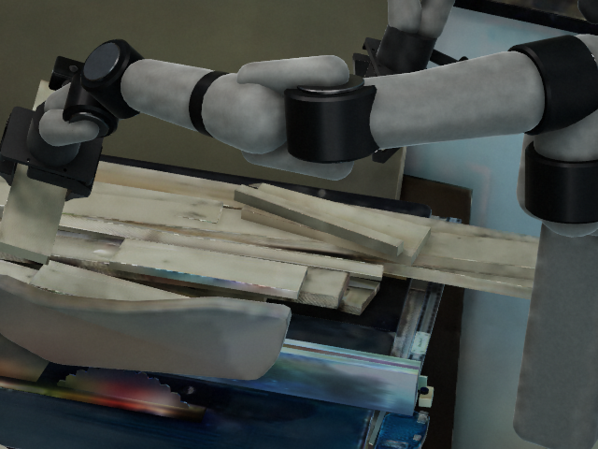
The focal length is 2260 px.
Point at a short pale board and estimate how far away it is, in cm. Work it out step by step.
Location: (241, 277)
Edge pixels: (115, 252), (303, 283)
Apparent size = sqrt((303 - 115)^2 + (283 - 252)^2) = 191 px
Actual size ≈ 24.4 cm
Distance = focal length * actual size / apparent size = 2260 * 24.4 / 191 = 288.7 cm
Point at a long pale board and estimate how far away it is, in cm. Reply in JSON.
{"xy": [192, 207], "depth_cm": 299.8}
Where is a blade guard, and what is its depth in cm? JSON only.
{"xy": [8, 306], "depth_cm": 265.3}
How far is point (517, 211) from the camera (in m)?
3.324
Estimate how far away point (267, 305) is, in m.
2.594
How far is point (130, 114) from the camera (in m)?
2.287
